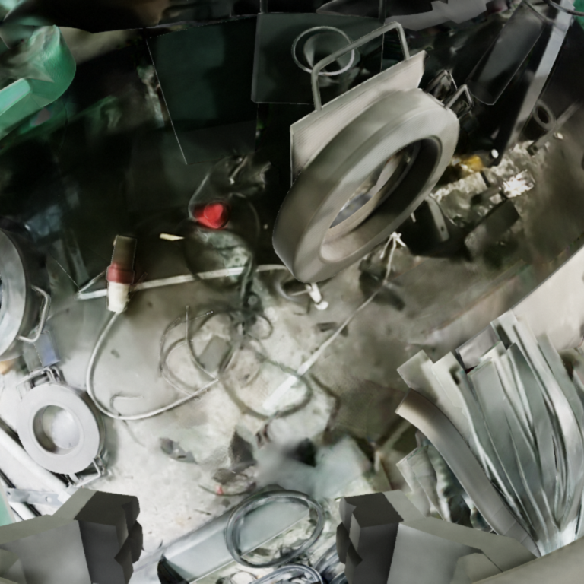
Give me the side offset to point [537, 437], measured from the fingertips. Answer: 0.284 m right
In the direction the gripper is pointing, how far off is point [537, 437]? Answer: 0.189 m
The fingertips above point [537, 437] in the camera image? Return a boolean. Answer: False
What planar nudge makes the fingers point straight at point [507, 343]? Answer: 0.262 m right; 0.016 m up
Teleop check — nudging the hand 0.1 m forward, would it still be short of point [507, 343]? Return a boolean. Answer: True
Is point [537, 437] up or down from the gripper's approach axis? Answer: Down
